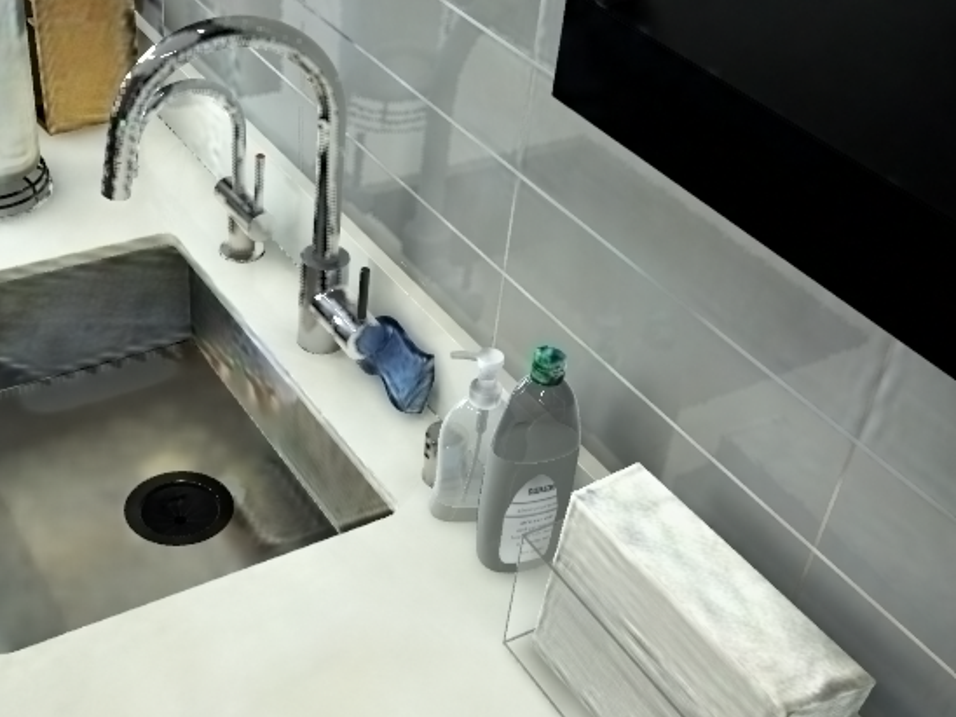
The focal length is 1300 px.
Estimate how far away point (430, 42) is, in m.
1.192
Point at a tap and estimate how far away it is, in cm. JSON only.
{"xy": [328, 234], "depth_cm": 133.5}
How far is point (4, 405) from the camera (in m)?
1.591
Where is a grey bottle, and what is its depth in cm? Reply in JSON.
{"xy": [548, 440], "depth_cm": 108.8}
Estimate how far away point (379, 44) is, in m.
1.272
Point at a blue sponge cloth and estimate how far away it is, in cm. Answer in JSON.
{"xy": [416, 374], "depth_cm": 133.1}
